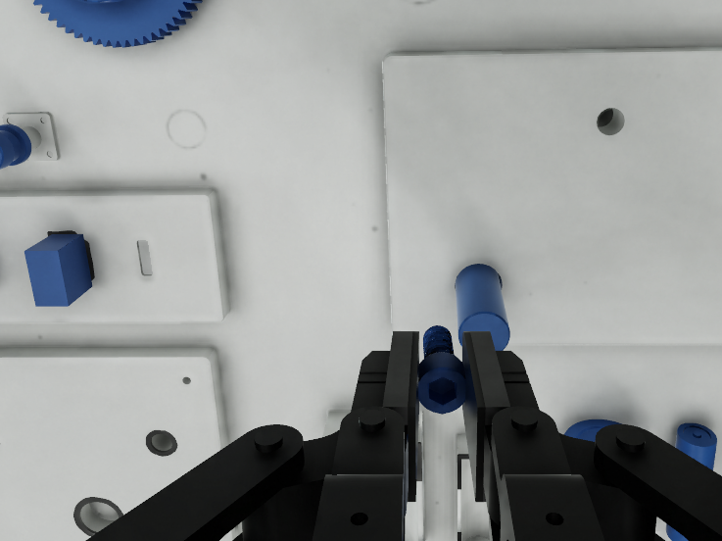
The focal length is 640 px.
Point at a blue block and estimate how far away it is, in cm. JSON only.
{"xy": [61, 267], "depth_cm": 22.0}
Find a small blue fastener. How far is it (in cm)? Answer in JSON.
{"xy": [437, 383], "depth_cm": 15.9}
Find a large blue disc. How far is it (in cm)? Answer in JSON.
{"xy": [118, 12], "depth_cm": 21.0}
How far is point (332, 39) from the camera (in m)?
0.221
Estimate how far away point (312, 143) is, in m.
0.231
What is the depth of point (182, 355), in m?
0.249
